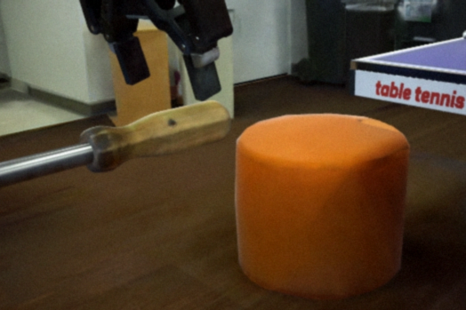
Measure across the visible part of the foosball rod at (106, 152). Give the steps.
Physical span ~ 3.2 cm
Edges: (101, 126), (111, 170)
Apparent span = sqrt((111 - 101)**2 + (170 - 126)**2) = 45 px
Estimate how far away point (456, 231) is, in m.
2.030
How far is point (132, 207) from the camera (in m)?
2.280
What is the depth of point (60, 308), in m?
1.609
